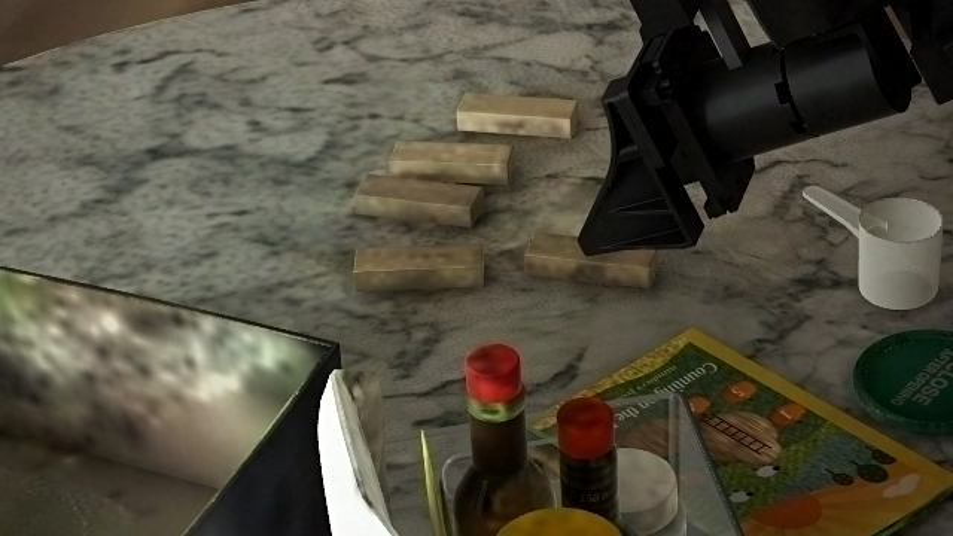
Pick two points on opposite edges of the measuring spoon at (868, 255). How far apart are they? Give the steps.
Actual span ≈ 5.5 cm
Opposite edges: (863, 296), (875, 201)
Span in the image = √((875 - 863)² + (296 - 201)²) = 96 px
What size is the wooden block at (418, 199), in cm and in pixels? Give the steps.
Actual span ≈ 7.8 cm
Opposite edges: (356, 193), (482, 207)
Span in the image = √((482 - 356)² + (207 - 193)²) = 127 px
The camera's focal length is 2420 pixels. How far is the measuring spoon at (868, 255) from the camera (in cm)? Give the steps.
Depth = focal length × actual span / span in the image = 2420 × 5.5 / 96 = 138.6 cm
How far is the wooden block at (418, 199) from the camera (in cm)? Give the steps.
Depth = focal length × actual span / span in the image = 2420 × 7.8 / 127 = 148.6 cm
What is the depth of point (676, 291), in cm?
140.3
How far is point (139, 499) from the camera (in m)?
1.273
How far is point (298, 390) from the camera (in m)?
1.154
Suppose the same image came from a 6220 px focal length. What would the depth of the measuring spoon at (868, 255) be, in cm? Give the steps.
Depth = focal length × actual span / span in the image = 6220 × 5.5 / 96 = 356.4 cm
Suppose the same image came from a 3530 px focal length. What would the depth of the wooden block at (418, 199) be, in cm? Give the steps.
Depth = focal length × actual span / span in the image = 3530 × 7.8 / 127 = 216.8 cm
